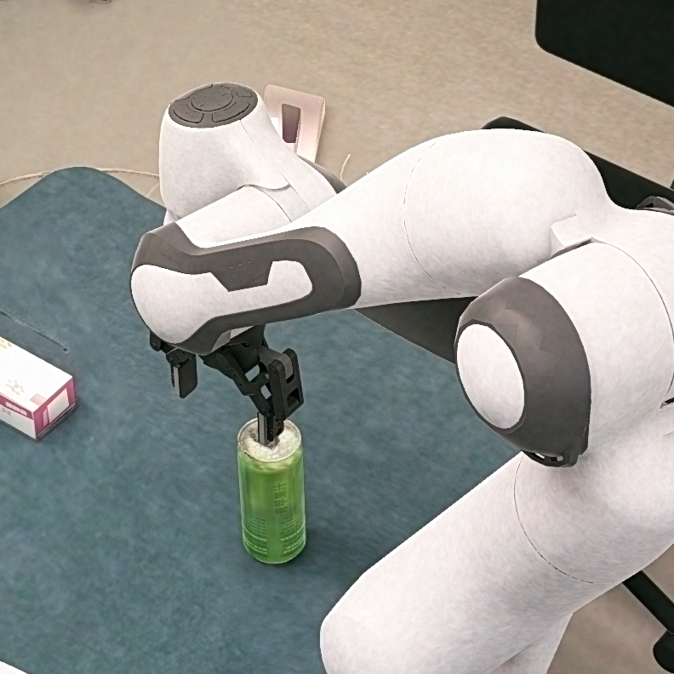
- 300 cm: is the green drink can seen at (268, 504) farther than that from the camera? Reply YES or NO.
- NO
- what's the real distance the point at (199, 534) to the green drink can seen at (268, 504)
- roughly 12 cm
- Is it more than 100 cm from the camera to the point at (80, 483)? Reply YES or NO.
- YES
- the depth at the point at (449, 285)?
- roughly 163 cm
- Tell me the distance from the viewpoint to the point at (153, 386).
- roughly 243 cm
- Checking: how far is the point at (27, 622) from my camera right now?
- roughly 221 cm
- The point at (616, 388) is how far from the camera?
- roughly 149 cm
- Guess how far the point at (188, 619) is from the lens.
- roughly 222 cm
